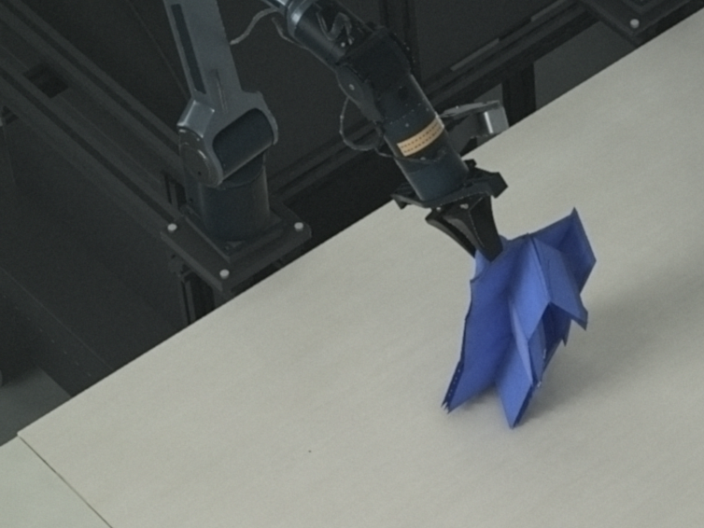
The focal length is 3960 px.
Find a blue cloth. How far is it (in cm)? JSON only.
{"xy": [546, 298], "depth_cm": 402.9}
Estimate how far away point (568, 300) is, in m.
4.056
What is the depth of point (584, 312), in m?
4.077
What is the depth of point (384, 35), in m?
3.943
